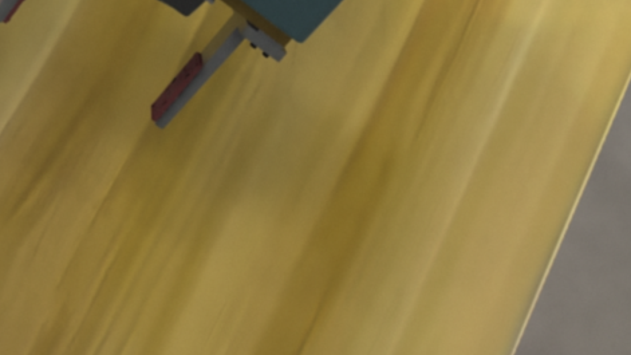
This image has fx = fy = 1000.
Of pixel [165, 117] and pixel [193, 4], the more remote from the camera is pixel [165, 117].
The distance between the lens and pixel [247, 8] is 48.4 centimeters.
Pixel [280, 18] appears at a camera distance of 48.5 centimeters.
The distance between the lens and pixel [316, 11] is 48.7 centimeters.
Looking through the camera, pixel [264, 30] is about 49.1 centimeters away.
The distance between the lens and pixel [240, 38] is 50.0 centimeters.
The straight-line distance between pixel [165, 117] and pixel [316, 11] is 9.6 centimeters.
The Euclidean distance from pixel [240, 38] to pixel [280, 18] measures 2.6 centimeters.
